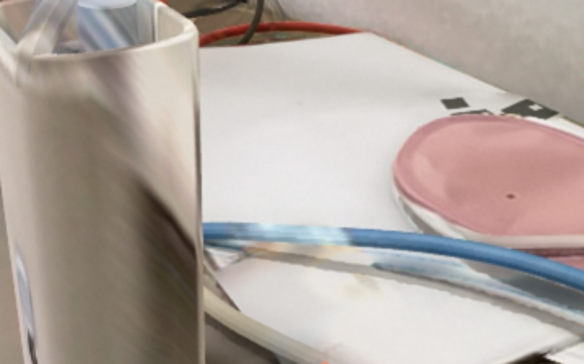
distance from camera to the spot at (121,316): 20 centimeters.
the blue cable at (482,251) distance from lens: 26 centimeters.
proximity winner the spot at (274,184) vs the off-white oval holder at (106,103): The off-white oval holder at (106,103).
